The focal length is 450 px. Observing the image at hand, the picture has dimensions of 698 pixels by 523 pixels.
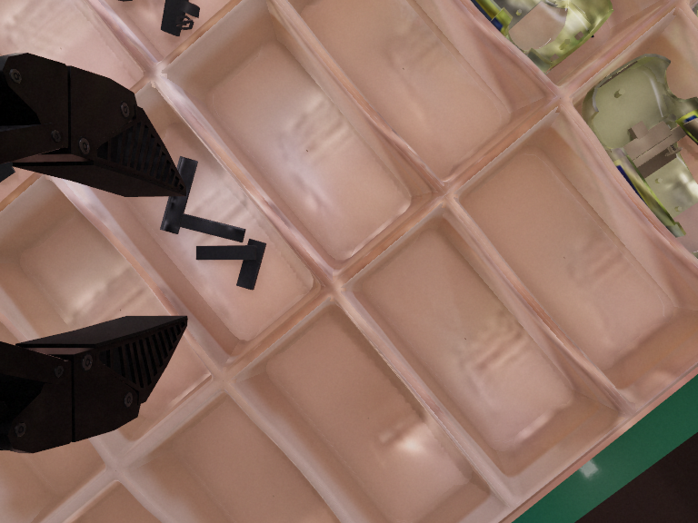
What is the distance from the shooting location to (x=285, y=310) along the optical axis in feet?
0.937

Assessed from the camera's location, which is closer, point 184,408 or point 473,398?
point 184,408

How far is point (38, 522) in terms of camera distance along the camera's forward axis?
270 millimetres

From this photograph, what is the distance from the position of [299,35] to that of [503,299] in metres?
0.192

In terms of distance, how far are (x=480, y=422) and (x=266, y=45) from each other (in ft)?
0.890

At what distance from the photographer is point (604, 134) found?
0.877 feet

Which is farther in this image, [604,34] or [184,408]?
[604,34]

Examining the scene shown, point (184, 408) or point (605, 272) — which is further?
point (605, 272)

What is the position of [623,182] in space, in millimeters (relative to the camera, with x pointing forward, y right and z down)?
(247, 149, -43)

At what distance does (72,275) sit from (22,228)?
0.130 ft

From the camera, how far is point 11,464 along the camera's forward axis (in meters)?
0.285

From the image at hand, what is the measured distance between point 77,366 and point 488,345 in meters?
0.227

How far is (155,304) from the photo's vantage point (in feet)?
0.956

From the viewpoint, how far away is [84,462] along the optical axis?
11.58 inches

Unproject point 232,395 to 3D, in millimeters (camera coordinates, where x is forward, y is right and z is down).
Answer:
(249, -64, 74)

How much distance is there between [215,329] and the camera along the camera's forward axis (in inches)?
10.78

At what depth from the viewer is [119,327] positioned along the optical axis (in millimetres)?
167
